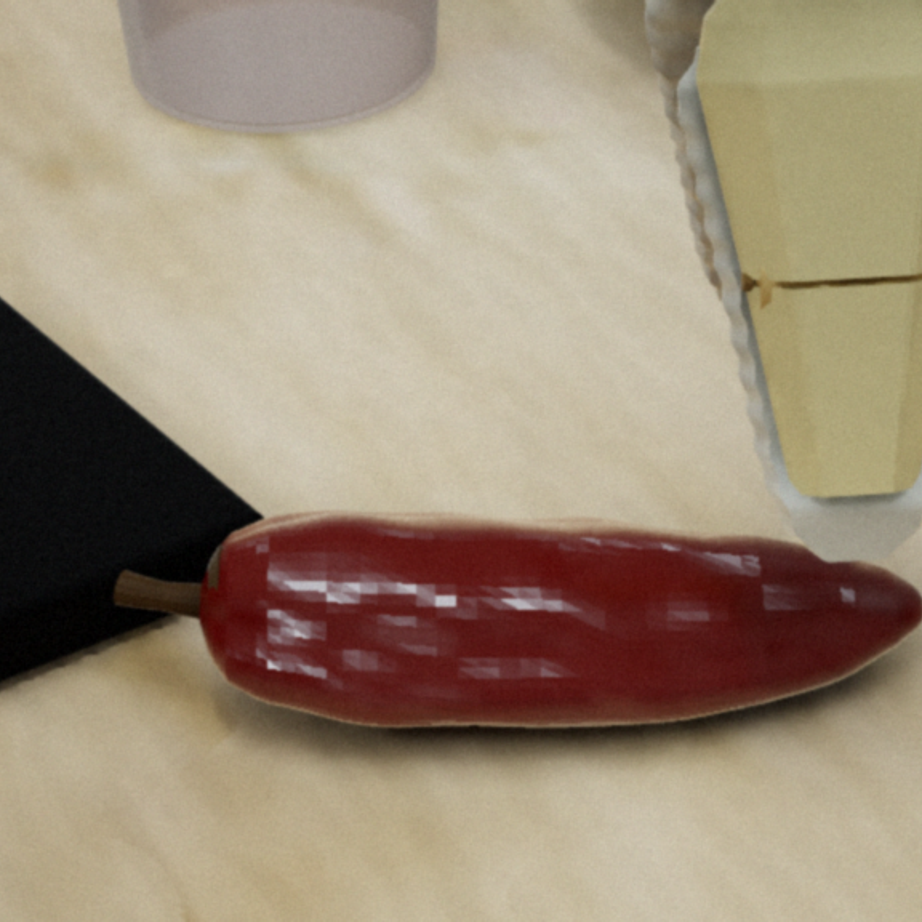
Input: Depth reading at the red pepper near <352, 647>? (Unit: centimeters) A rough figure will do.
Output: 61
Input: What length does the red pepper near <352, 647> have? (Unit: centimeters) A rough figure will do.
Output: 13
